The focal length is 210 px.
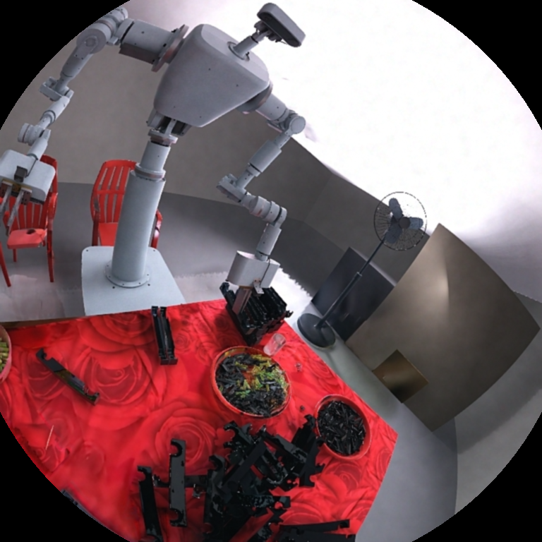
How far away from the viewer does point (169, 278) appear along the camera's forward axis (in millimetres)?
1048

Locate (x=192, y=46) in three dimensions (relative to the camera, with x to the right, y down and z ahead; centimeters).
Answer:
(-19.0, -54.2, 27.2)

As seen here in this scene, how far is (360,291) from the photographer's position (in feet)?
6.406

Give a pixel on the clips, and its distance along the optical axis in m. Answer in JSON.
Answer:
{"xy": [353, 429], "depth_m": 0.527}

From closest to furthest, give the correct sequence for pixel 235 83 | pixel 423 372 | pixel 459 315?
pixel 235 83
pixel 459 315
pixel 423 372

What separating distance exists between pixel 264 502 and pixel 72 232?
7.119 ft

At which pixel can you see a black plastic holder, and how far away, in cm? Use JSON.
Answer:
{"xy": [224, 291], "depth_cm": 71.5}

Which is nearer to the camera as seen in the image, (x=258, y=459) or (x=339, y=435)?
(x=258, y=459)

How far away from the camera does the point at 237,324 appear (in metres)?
0.745

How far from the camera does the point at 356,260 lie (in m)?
2.031

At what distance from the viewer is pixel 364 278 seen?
1.939m

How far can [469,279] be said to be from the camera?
1.216 meters

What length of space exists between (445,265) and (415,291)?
364 millimetres

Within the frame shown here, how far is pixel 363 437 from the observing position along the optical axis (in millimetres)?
513

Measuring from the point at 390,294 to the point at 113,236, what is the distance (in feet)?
7.406

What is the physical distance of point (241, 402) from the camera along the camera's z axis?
1.554 feet

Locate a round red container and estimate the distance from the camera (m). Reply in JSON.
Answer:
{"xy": [351, 458], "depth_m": 0.417}

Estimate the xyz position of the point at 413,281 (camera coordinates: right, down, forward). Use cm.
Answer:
(126.3, 9.0, 156.4)

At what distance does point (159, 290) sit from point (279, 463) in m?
0.896

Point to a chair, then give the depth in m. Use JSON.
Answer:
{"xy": [105, 231], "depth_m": 1.091}

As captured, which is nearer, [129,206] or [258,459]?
[258,459]
